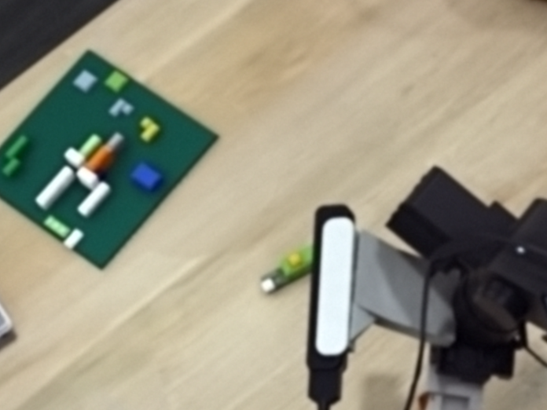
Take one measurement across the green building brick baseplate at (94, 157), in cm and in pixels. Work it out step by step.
True span ≈ 16.1 cm
Edges: (36, 224), (153, 91)
Span in pixels = sqrt((153 - 36)^2 + (224 - 91)^2) = 177 px
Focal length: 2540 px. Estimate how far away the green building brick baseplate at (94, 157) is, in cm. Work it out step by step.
Distance from the camera = focal length * true span / span in pixels = 2540 * 16.1 / 177 = 231.0 cm
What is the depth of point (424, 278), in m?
1.87
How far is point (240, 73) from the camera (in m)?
2.27
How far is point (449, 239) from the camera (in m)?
1.79
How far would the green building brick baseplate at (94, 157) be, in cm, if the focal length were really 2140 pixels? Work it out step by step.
Distance from the camera = focal length * true span / span in pixels = 2140 * 16.1 / 177 = 194.7 cm
